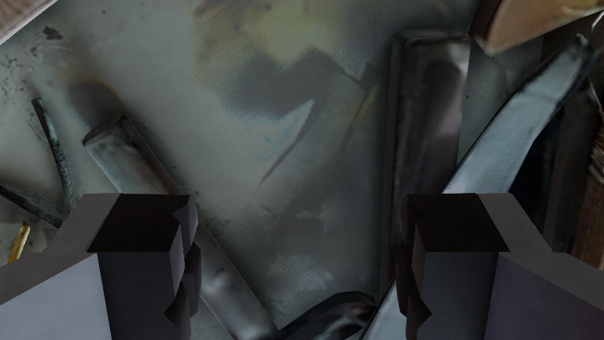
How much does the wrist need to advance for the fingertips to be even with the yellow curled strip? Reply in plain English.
In the gripper's forward direction, the gap from the tips to the yellow curled strip measures 6.4 inches.
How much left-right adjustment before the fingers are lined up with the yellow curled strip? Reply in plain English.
The side-to-side move that centers the gripper on the yellow curled strip is 5.1 inches to the left.
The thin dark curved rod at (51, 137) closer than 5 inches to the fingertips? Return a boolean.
False
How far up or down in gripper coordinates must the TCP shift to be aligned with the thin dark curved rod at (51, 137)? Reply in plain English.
For the arm to point straight at the thin dark curved rod at (51, 137), its up/down shift in the gripper frame is 2.1 inches down.
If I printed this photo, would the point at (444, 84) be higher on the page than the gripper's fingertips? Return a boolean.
True.
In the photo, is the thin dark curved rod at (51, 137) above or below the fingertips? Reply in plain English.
The thin dark curved rod at (51, 137) appears above the fingertips in the photo.
